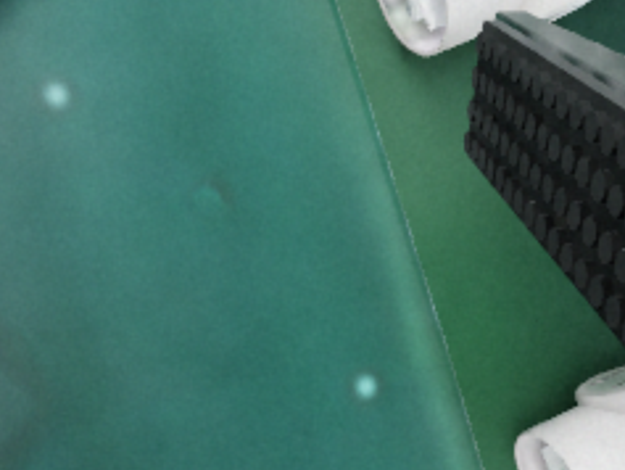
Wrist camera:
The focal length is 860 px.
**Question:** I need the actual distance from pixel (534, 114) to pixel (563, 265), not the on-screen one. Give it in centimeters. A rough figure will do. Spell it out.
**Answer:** two centimetres

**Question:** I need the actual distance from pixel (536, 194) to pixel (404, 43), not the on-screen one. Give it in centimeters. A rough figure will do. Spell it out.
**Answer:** twenty-one centimetres

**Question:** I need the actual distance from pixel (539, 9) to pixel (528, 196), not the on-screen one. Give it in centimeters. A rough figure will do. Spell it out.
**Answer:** nineteen centimetres

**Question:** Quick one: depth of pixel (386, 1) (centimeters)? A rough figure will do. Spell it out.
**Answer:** thirty-one centimetres

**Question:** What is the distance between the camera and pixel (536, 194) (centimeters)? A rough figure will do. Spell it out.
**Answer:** eleven centimetres

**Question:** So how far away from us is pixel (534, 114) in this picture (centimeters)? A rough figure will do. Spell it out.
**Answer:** ten centimetres

